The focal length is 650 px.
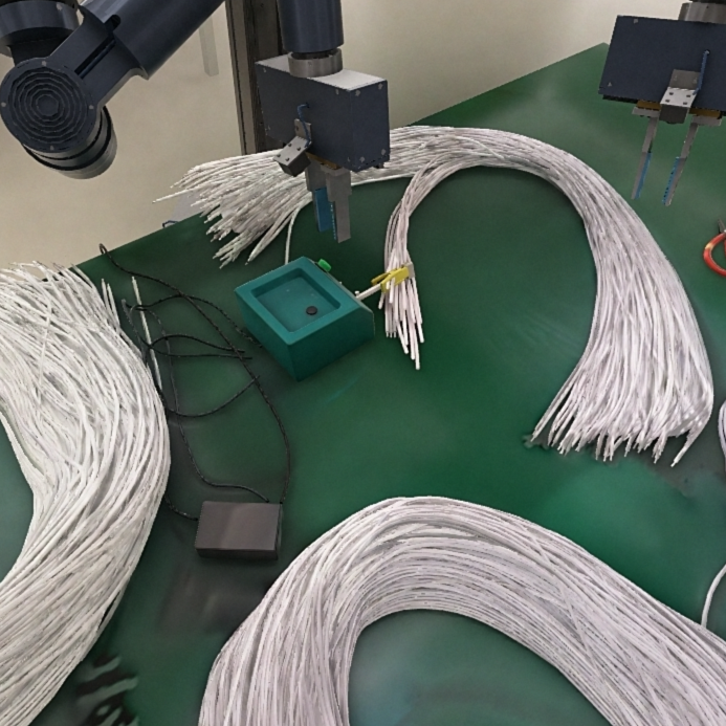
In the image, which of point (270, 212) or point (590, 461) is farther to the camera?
point (270, 212)

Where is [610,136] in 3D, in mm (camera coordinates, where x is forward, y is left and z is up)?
(1012, -382, 349)

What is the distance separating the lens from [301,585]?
0.502 metres

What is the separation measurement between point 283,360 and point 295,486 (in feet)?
0.459

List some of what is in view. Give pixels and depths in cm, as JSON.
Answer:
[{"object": "dark grey power adapter", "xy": [224, 522], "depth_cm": 57.5}, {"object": "teal machine", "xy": [316, 328], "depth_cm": 65.8}]

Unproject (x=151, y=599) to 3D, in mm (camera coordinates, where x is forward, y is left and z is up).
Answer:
(556, 182, -203)

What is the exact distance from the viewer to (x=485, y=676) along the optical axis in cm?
53.3

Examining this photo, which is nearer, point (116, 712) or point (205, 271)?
point (116, 712)

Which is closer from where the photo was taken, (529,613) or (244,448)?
(529,613)

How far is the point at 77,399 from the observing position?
60.2 centimetres

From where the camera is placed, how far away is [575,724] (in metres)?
0.515

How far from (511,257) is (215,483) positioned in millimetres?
469

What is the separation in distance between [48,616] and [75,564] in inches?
1.63

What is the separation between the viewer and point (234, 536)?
568 millimetres

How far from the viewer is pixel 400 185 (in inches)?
35.90

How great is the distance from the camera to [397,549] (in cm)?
53.2

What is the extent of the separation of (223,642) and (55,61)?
0.494m

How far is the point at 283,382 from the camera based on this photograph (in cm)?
70.0
